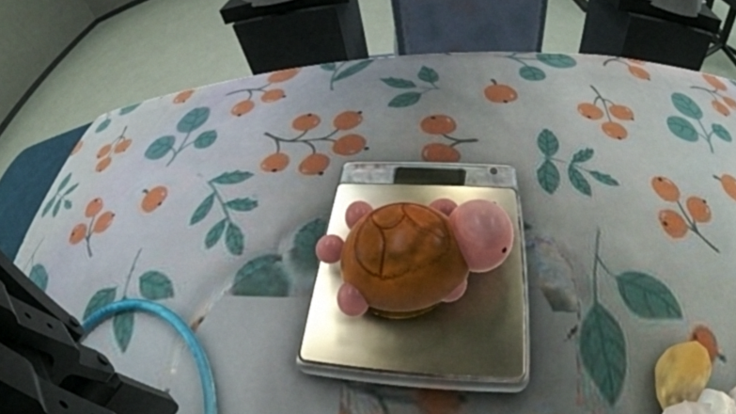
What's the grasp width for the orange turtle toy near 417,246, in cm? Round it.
5 cm
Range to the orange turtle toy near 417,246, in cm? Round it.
14 cm
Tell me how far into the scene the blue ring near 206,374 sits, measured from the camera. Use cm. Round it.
17 cm
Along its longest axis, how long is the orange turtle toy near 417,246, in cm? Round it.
8 cm
